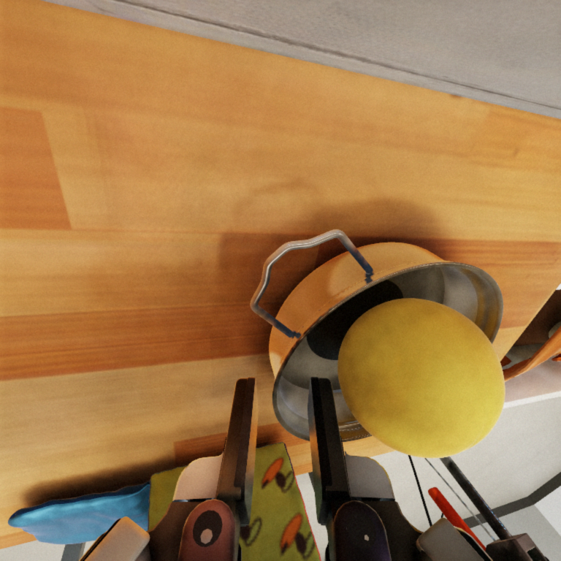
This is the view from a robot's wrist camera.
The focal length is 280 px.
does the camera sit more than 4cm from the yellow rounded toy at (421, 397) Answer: Yes
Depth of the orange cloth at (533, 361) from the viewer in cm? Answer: Close to 24.5cm.
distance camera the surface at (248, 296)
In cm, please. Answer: Estimated at 11.2cm.
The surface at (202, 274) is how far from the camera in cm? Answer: Its depth is about 10.1cm.
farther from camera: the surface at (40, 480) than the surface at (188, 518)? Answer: Yes
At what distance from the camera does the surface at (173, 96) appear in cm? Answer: It's roughly 7.2cm from the lens.
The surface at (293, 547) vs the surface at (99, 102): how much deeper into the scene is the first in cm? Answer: Roughly 6.0cm farther from the camera.
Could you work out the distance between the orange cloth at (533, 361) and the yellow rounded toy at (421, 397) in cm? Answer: ~23.9cm
